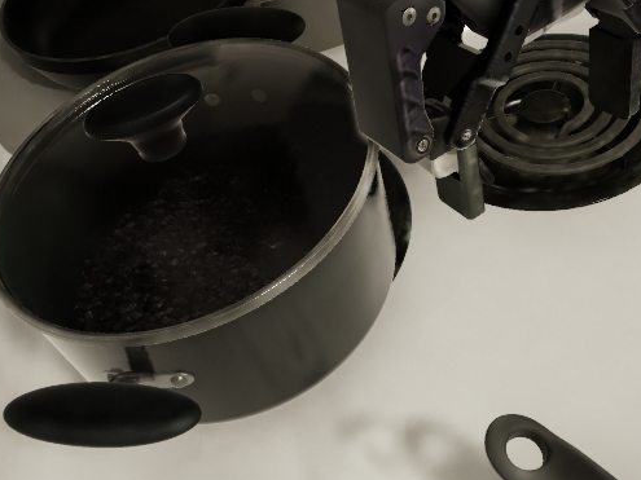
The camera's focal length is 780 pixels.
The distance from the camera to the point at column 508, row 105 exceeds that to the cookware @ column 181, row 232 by 25 cm.
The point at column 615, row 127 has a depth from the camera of 54 cm.
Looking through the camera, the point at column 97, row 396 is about 36 cm away.
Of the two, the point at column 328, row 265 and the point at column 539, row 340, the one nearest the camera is the point at column 328, row 265.
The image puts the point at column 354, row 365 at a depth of 48 cm.
